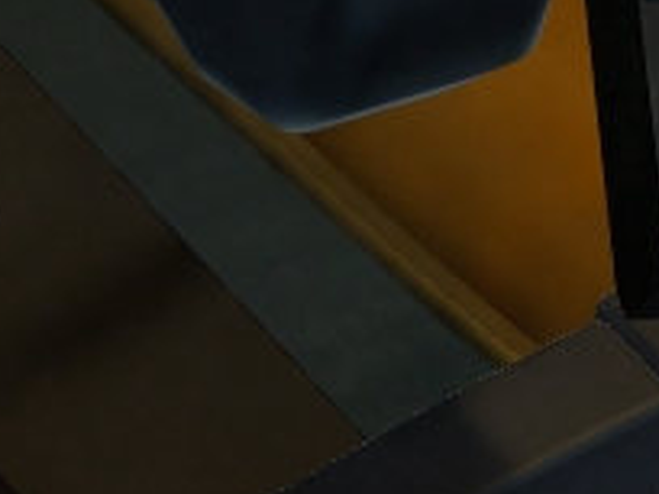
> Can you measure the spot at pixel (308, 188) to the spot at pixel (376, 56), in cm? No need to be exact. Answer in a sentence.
In the real scene, the spot at pixel (308, 188) and the spot at pixel (376, 56) are separated by 55 centimetres, point to point.
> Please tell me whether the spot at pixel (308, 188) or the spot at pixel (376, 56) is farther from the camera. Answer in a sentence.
Between the spot at pixel (376, 56) and the spot at pixel (308, 188), the one that lies farther from the camera is the spot at pixel (308, 188).
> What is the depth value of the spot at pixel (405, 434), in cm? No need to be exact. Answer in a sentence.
Along the camera's viewing axis, the spot at pixel (405, 434) is 65 centimetres out.
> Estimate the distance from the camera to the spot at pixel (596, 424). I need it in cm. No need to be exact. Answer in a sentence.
The camera is separated from the spot at pixel (596, 424) by 65 centimetres.
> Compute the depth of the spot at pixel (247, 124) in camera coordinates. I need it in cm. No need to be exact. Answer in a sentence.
The spot at pixel (247, 124) is at a depth of 94 centimetres.
